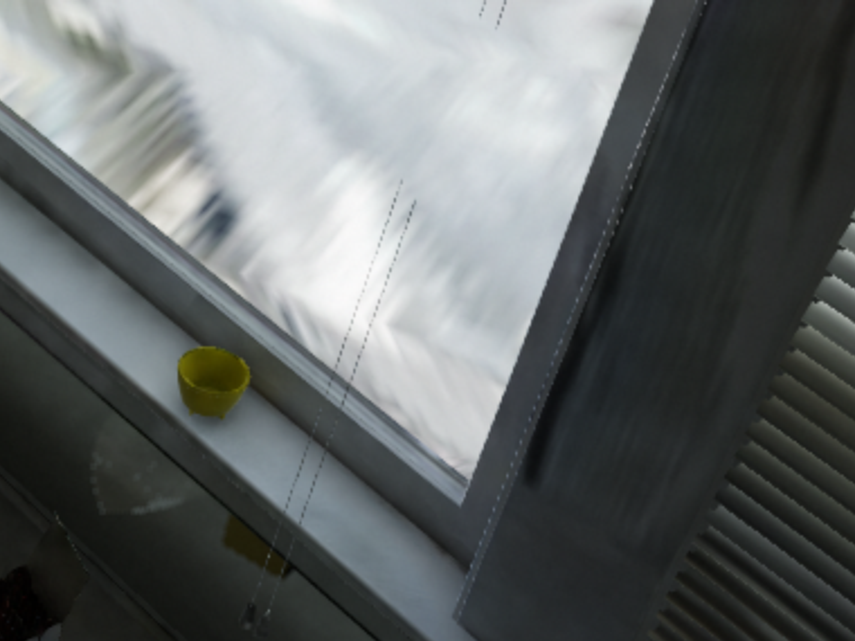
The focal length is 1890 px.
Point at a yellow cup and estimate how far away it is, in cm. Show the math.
Location: (201, 385)
Endpoints: (178, 383), (249, 383)
Apparent size = 249 - 178 = 71 px
True size ≈ 5.8 cm
Distance = focal length × true size / apparent size = 1890 × 5.8 / 71 = 154.4 cm
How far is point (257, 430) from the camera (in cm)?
155.2
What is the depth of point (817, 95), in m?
1.05
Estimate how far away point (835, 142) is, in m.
1.05
